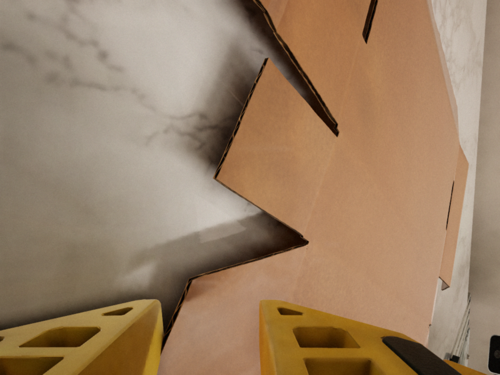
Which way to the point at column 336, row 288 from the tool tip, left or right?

right

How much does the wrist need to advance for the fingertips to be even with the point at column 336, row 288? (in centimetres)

~5.4 cm

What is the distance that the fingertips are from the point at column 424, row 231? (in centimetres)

~23.8 cm

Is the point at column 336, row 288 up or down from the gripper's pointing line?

down

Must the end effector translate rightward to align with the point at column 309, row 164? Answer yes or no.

yes

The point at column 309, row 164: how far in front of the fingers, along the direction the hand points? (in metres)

~0.045 m

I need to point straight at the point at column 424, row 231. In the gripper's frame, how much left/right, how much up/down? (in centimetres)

right by 15.5 cm, then down by 5.8 cm

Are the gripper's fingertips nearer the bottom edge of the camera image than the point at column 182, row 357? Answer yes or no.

no

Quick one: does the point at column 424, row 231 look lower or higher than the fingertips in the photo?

higher

